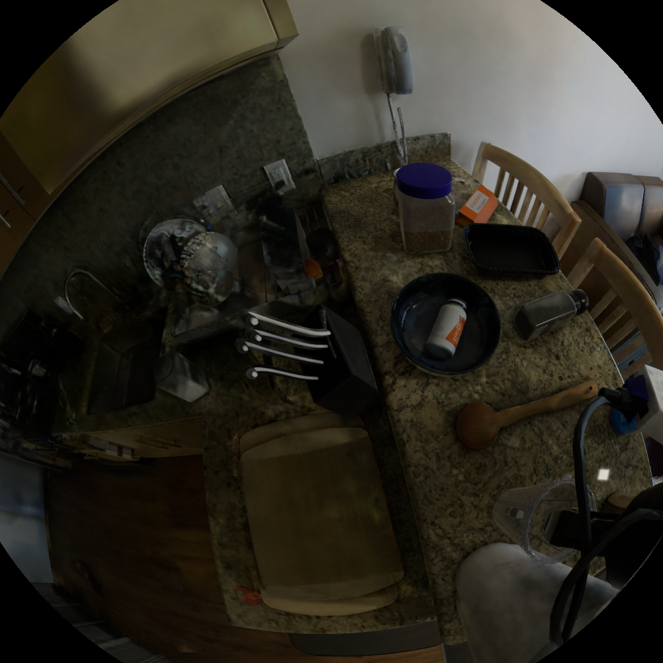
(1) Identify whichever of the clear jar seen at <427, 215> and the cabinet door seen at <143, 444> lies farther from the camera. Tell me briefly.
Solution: Looks like the cabinet door.
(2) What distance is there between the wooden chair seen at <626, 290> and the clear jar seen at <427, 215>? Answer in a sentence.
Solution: That's roughly 52.0cm.
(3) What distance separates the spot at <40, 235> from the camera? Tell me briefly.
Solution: Roughly 56.0cm.
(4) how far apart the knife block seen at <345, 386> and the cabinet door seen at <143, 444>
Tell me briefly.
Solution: Around 125.7cm, point to point.
